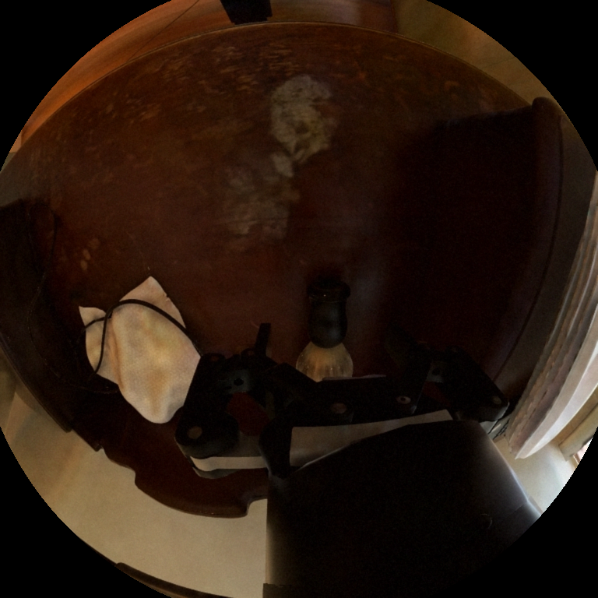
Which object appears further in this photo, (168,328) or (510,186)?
(168,328)

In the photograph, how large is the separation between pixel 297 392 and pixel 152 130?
226 millimetres

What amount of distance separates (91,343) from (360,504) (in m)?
0.36

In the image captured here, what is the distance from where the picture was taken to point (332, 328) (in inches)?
6.99

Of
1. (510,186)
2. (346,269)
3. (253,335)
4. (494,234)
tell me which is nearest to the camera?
(510,186)

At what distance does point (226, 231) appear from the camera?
175 millimetres

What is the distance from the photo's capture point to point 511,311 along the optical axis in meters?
0.09

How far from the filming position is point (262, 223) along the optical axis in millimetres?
173

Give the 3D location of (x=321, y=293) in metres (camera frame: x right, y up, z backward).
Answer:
(0.017, 0.004, -0.167)

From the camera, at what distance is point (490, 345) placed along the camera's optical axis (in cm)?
10.2

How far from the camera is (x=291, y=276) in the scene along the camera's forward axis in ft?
0.64

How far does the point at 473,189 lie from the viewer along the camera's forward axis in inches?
4.38

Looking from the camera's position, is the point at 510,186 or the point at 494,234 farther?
the point at 494,234

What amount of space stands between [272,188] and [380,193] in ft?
0.29

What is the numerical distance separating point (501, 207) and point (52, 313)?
553 mm

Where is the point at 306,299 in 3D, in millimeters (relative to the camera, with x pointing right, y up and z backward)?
(7, 0, -207)

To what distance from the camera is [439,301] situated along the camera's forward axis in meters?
0.17
